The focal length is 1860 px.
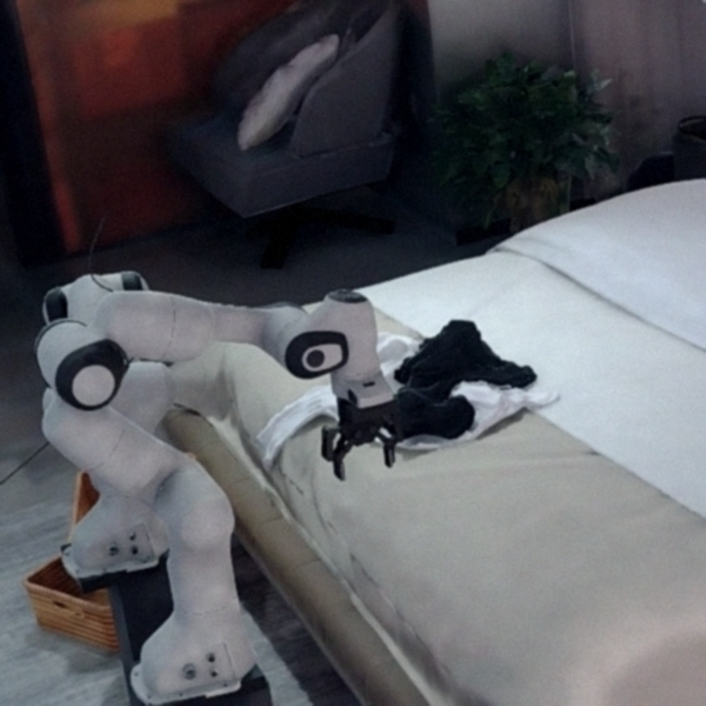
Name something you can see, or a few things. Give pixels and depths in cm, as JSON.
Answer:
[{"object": "black clothes", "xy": [419, 392], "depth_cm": 403.9}, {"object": "white shirt", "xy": [483, 399], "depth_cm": 401.3}]

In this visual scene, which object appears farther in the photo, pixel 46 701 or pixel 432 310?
pixel 432 310

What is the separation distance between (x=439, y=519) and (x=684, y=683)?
0.675 metres

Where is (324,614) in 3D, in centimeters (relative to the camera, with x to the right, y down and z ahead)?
(-5.8, 53.9, 384.8)

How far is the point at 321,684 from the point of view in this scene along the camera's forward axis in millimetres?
4031

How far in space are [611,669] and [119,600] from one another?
103.5 centimetres

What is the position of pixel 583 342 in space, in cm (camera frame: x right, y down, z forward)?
(53.1, -2.4, 428.7)

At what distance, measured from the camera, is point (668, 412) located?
12.827 feet

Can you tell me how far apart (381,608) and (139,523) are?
0.516 metres

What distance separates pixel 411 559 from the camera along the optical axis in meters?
3.657

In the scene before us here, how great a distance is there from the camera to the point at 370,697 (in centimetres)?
361.7

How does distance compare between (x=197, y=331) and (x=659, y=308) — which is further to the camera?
(x=659, y=308)

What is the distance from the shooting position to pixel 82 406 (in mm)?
2922

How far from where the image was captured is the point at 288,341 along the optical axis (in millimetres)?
3108

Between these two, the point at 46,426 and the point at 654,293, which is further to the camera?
the point at 654,293

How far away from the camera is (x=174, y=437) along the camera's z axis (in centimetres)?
476.7

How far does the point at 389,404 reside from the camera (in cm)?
316.5

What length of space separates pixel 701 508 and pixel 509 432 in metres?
0.538
